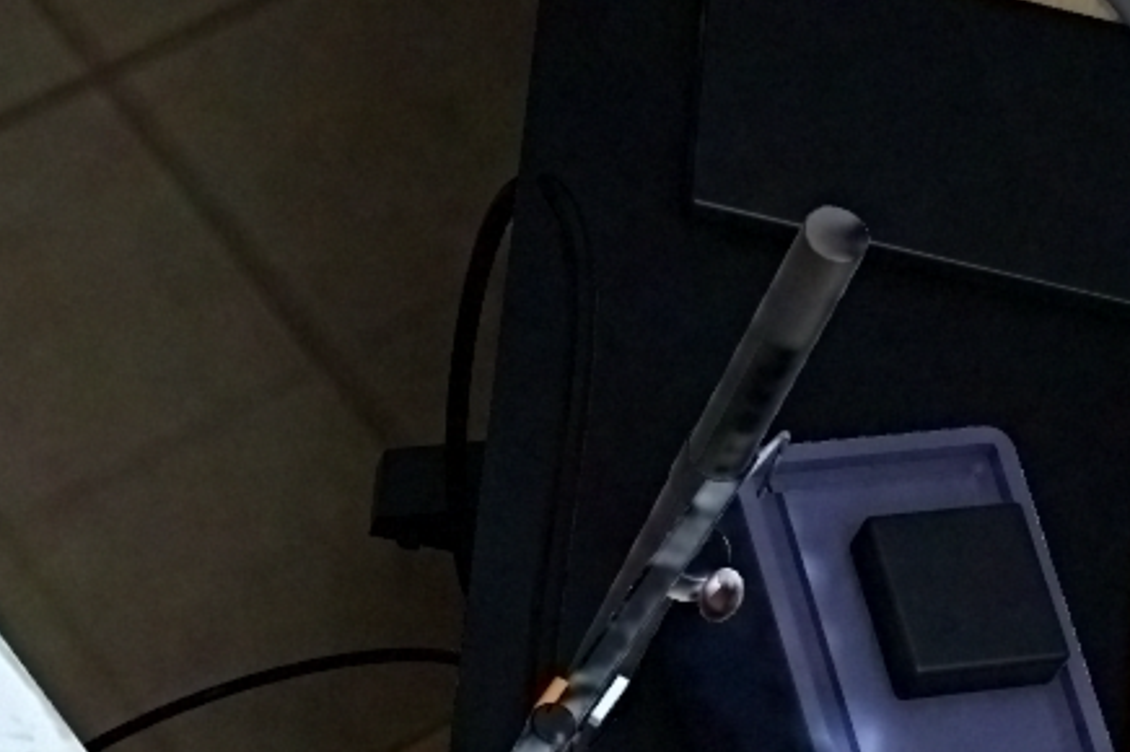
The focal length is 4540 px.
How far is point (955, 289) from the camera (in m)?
3.277
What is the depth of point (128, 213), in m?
4.028
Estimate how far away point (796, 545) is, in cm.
286.2
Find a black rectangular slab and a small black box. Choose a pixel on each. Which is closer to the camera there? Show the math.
Black rectangular slab: at (1025, 146), depth ≈ 332.5 cm
Small black box: at (934, 631), depth ≈ 280.8 cm
Depths: 280.8 < 332.5
Closer to the camera: small black box
